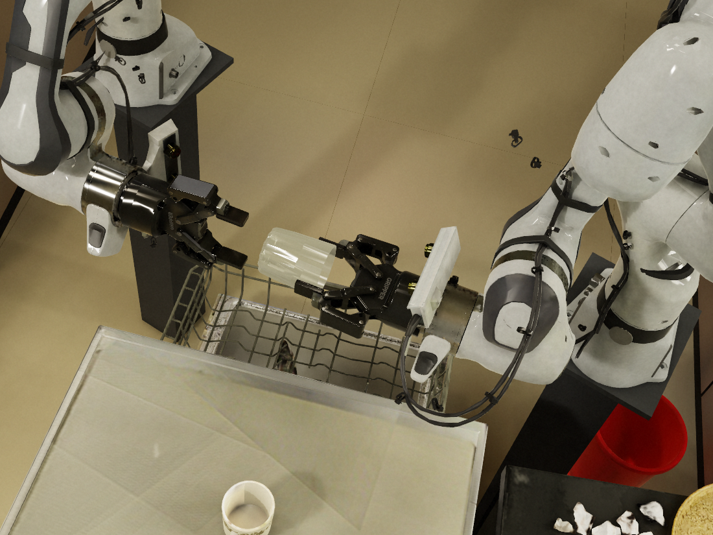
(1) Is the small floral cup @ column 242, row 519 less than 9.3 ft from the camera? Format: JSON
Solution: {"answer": true}
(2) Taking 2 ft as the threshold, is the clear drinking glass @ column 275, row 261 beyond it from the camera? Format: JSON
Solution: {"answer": true}
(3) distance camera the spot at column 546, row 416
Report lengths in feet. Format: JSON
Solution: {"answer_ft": 5.3}
